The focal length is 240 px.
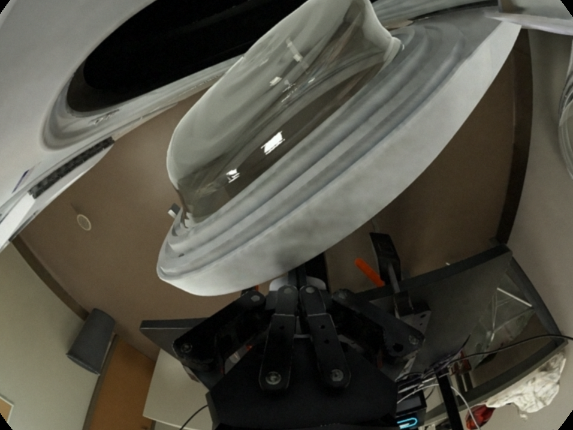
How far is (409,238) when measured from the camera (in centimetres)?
121.2

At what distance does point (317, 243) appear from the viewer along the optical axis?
0.130 metres

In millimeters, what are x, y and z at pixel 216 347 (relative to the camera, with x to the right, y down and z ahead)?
(-32, 61, 96)

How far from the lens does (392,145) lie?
10.2 centimetres

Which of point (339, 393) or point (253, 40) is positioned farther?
point (253, 40)

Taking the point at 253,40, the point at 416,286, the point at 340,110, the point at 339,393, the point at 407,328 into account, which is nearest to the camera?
the point at 339,393

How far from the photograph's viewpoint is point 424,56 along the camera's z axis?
0.415 ft

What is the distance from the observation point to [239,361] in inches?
3.75

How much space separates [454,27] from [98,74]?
0.466 metres

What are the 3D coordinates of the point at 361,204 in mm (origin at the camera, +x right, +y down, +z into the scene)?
(38, -5, 118)

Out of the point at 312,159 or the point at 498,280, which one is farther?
the point at 498,280

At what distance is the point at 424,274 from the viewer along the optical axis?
0.257m

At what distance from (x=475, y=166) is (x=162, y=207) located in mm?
1615

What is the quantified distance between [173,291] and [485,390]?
1934 millimetres

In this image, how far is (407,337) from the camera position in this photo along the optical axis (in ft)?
0.316

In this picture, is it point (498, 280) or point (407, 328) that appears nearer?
point (407, 328)

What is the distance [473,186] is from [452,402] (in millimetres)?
1084

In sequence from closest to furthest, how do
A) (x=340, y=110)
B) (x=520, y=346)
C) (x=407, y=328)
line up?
(x=407, y=328), (x=340, y=110), (x=520, y=346)

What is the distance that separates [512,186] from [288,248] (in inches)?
61.58

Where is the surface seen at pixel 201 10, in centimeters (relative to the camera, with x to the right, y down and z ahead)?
(-20.5, -49.5, 40.6)

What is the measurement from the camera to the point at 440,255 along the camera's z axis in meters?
1.297

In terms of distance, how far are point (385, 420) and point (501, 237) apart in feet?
5.798

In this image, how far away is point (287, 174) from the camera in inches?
5.21
